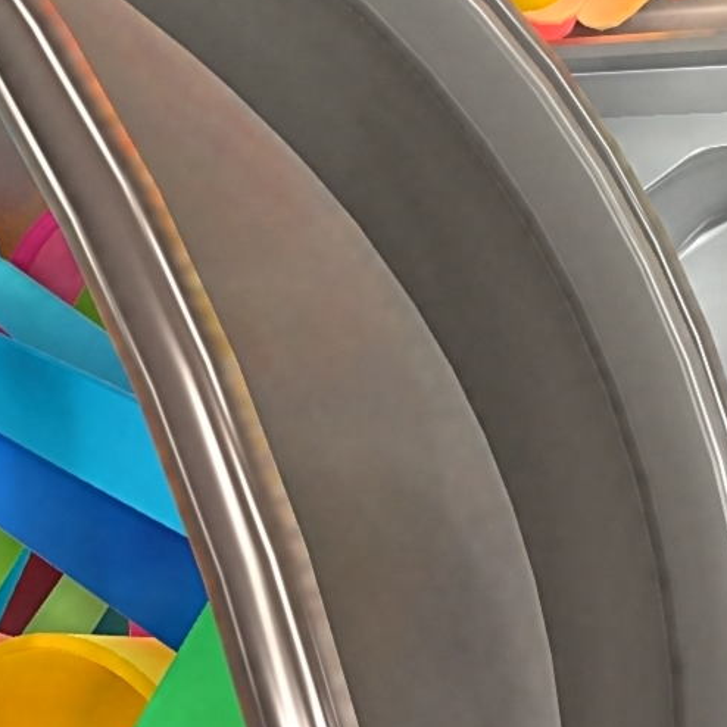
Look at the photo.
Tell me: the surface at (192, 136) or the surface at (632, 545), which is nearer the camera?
surface at (192, 136)
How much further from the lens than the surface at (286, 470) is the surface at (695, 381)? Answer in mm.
64
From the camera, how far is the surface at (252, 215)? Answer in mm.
97
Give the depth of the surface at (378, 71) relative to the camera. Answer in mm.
194
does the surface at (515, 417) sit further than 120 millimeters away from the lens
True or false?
True
